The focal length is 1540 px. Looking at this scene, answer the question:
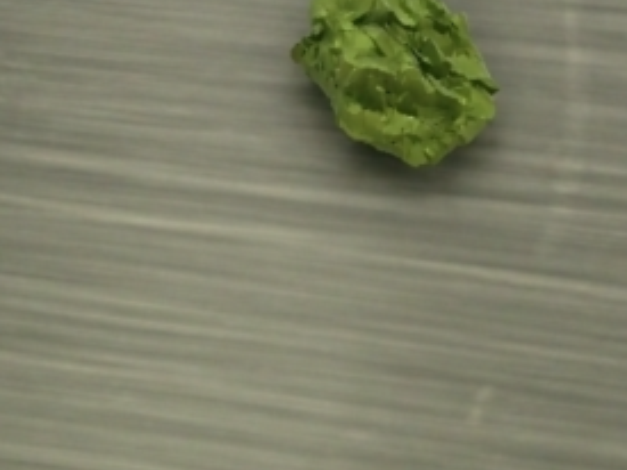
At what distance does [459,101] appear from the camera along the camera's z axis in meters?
0.276

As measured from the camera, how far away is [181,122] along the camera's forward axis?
0.980ft

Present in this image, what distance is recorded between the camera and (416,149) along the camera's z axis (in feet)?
0.906

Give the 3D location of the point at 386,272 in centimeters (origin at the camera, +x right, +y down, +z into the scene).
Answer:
(1.4, 0.7, 29.1)

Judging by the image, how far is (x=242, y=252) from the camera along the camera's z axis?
0.293m

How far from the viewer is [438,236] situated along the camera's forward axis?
0.291m

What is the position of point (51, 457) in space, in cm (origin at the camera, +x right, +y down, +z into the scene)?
(-4.9, 4.1, 28.8)

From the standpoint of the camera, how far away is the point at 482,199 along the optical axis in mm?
292

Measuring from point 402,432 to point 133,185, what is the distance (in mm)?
69

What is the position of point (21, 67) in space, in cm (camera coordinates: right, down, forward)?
(-5.8, -3.3, 30.3)

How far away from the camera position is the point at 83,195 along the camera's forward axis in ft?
0.975

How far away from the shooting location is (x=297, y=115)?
0.298 m

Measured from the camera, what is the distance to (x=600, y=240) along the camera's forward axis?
28.9 cm
